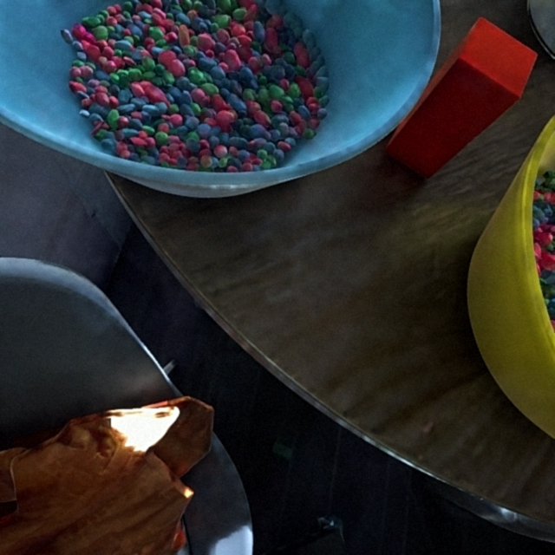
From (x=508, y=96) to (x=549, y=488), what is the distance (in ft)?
0.561

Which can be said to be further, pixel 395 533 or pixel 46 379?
pixel 395 533

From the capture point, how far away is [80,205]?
0.840 metres

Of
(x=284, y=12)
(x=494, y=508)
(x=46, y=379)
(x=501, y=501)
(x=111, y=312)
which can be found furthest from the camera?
(x=494, y=508)

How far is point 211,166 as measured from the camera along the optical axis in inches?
6.20

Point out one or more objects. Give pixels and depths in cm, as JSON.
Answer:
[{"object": "red block", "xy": [477, 82], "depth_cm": 13.7}, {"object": "yellow bowl", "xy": [495, 290], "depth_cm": 13.1}, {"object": "gravel", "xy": [114, 32], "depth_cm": 16.6}]

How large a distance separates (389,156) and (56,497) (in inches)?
23.41

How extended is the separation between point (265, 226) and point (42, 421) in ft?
2.093

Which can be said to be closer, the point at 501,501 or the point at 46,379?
the point at 501,501

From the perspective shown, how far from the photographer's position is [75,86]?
15.1 centimetres

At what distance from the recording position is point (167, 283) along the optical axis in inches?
45.94

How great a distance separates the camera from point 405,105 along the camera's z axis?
112 mm

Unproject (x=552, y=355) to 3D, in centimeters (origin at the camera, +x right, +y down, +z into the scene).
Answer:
(7.9, 2.2, 10.0)

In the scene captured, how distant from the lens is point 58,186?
80.6cm

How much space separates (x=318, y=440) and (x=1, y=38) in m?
1.195

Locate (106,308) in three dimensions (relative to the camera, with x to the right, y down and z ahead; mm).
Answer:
(-208, 37, 426)

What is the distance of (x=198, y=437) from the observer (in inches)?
24.87

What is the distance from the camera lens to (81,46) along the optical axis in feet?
0.522
